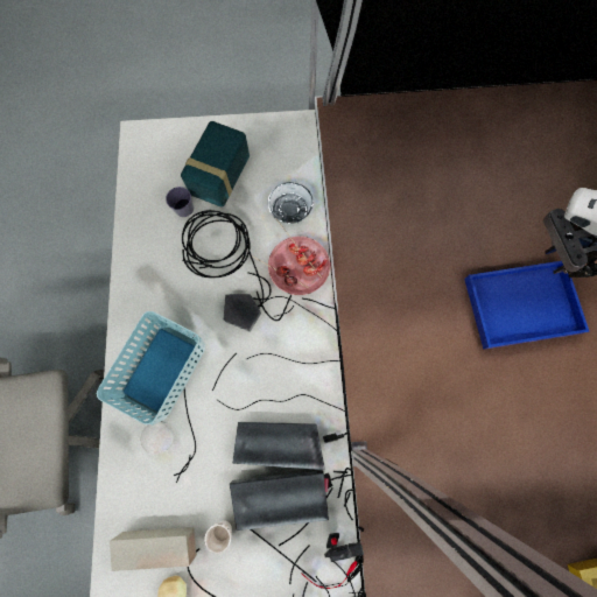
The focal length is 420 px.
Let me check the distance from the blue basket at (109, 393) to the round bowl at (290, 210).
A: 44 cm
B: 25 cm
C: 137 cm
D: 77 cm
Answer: D
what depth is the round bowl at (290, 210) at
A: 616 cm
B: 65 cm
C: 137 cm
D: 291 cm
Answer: C
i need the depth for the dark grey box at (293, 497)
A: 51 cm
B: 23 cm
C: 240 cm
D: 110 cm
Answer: D
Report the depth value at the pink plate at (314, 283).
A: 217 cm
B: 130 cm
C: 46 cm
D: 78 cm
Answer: B
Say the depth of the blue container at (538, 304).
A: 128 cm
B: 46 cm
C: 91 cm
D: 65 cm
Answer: A
